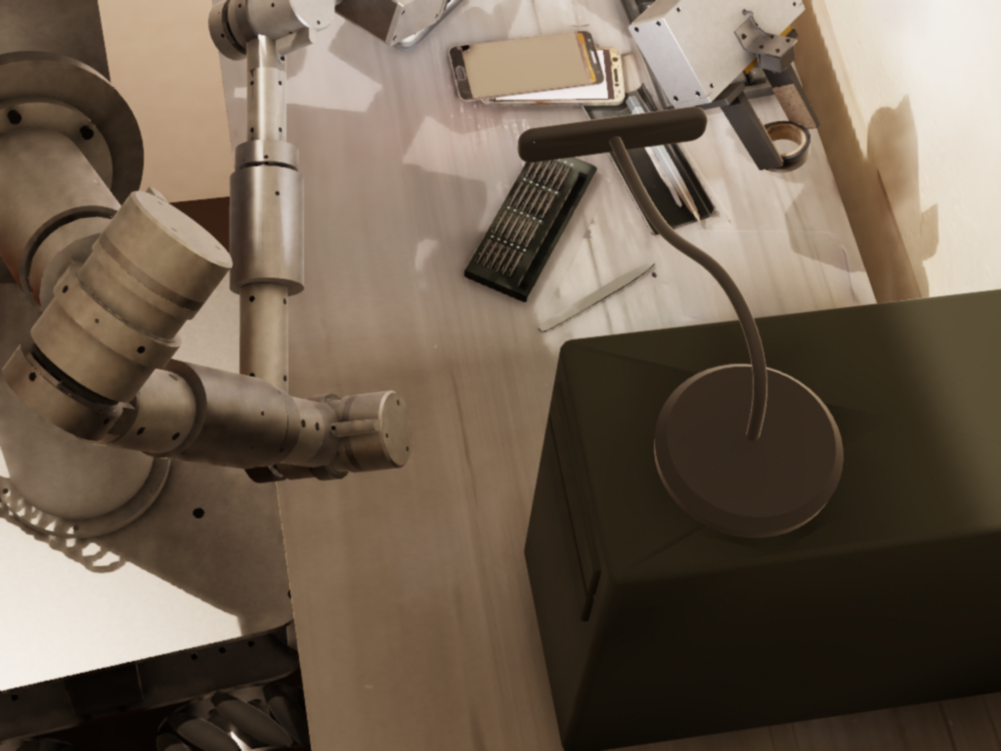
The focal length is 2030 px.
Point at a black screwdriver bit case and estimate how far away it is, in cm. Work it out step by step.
Position in the image: (531, 244)
Edge pixels: (501, 206), (560, 238)
Size in pixels = √((560 - 501)² + (238 - 206)²) = 67 px
True size ≈ 6.2 cm
Depth = focal length · true size / size in pixels = 2030 · 6.2 / 67 = 187.9 cm
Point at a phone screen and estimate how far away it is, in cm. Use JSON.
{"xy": [557, 65], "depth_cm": 192.4}
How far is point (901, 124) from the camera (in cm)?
192.5
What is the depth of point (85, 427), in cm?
121.5
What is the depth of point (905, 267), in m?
1.960
